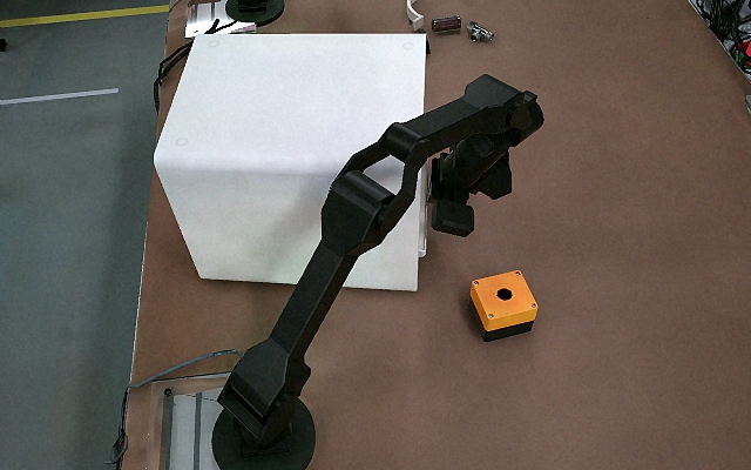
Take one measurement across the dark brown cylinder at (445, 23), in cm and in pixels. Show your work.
True span ≈ 6.6 cm
Opposite edges: (431, 26), (460, 22)
Span in pixels = √((460 − 431)² + (26 − 22)²) = 29 px
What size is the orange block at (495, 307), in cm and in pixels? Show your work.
True span ≈ 9.9 cm
Opposite edges: (471, 313), (533, 298)
Span in pixels = √((533 − 471)² + (313 − 298)²) = 64 px
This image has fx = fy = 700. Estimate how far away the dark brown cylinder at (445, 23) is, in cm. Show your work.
Distance = focal length × true span ÷ span in pixels = 700 × 6.6 ÷ 29 = 159.3 cm
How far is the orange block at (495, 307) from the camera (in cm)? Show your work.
Distance = focal length × true span ÷ span in pixels = 700 × 9.9 ÷ 64 = 108.3 cm
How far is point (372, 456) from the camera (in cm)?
94.0
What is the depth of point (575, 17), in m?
1.58
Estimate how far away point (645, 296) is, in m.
1.09
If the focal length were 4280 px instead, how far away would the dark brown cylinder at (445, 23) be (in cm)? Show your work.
Distance = focal length × true span ÷ span in pixels = 4280 × 6.6 ÷ 29 = 974.1 cm
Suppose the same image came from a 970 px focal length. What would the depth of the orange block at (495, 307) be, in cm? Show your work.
Distance = focal length × true span ÷ span in pixels = 970 × 9.9 ÷ 64 = 150.0 cm
